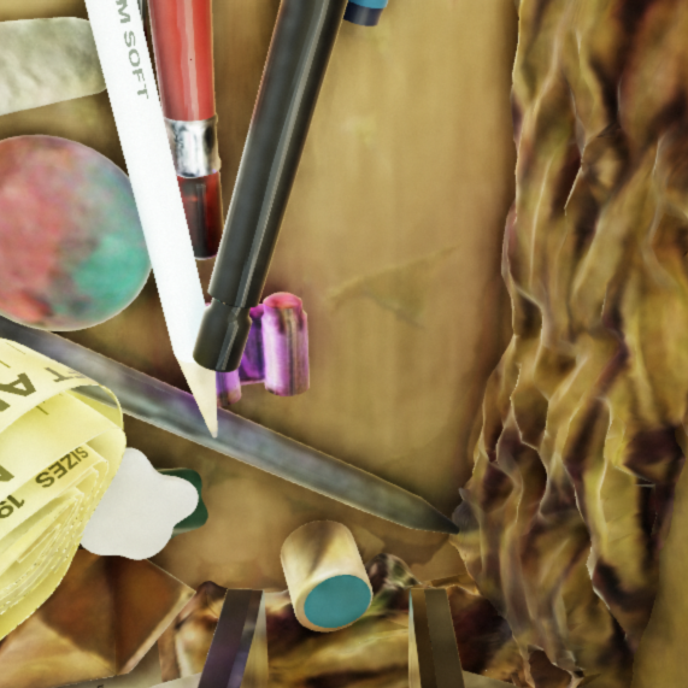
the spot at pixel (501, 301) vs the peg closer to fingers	peg
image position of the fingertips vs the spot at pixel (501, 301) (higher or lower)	lower
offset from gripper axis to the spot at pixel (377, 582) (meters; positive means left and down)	[-0.009, 0.010]
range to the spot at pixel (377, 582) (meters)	0.211
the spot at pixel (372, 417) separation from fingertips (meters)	0.047
